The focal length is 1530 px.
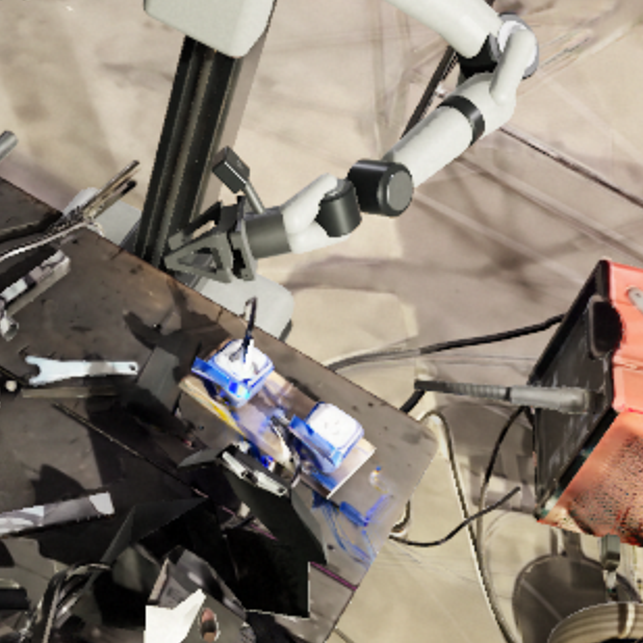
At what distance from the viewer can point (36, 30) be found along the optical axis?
339.3 cm

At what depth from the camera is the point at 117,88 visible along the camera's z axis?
334.7 centimetres

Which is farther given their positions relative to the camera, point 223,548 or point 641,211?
point 641,211

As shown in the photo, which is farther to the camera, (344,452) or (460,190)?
(460,190)

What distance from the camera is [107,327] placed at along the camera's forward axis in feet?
6.25

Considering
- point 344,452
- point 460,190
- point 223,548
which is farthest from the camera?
point 460,190

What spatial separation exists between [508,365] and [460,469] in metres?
0.29

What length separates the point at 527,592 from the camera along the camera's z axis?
2.86m

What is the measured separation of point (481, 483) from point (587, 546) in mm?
220

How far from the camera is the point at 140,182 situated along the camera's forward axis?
3201 mm

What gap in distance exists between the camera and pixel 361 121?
3.47 metres

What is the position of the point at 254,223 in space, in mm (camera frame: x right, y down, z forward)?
(-76, -111, 1739)

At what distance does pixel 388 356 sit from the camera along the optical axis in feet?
10.03

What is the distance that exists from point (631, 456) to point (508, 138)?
4.285 ft

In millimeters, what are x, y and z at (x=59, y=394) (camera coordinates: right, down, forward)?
(-314, 88, 1823)

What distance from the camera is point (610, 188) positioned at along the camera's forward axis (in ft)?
11.07

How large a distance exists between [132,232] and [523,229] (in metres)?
1.01
